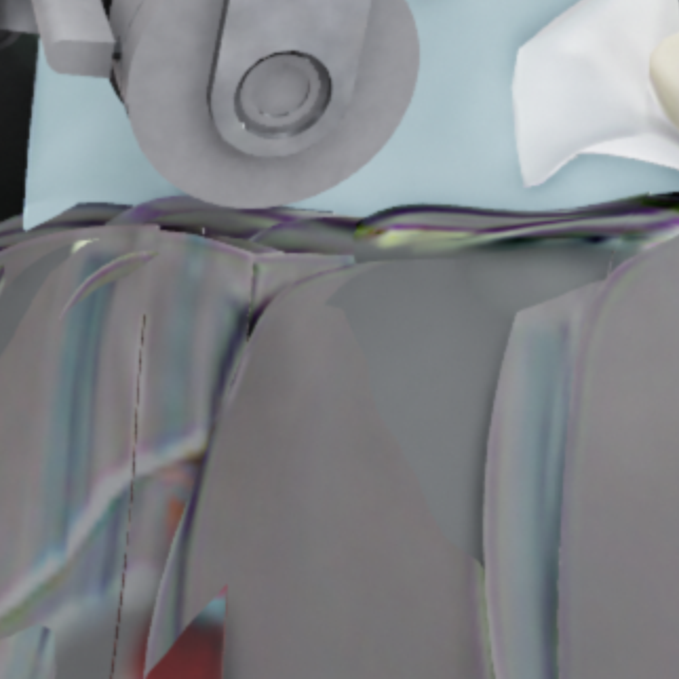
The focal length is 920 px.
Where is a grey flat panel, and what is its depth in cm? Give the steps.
Position in the image: (517, 602)
Edges: (485, 472), (562, 481)
Size in pixels = √((562 − 485)² + (481 − 472)²) = 78 px
True size ≈ 3.4 cm
Distance = focal length × true size / size in pixels = 920 × 3.4 / 78 = 40.1 cm
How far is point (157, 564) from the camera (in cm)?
44.4
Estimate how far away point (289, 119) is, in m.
0.231
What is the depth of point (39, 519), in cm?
47.0
